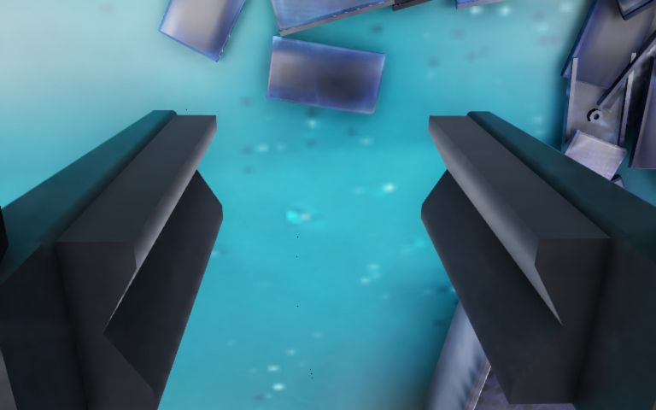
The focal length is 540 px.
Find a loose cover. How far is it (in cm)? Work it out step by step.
Pixel: (339, 78)
Opposite edges: (269, 66), (380, 85)
Size in the image = sqrt((380 - 269)^2 + (85 - 66)^2) = 113 px
Real size ≈ 2.8 cm
Depth = focal length * real size / size in the image = 540 * 2.8 / 113 = 13.4 cm
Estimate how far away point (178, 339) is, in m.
0.072
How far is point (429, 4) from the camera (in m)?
0.130
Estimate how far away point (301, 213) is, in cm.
15.1
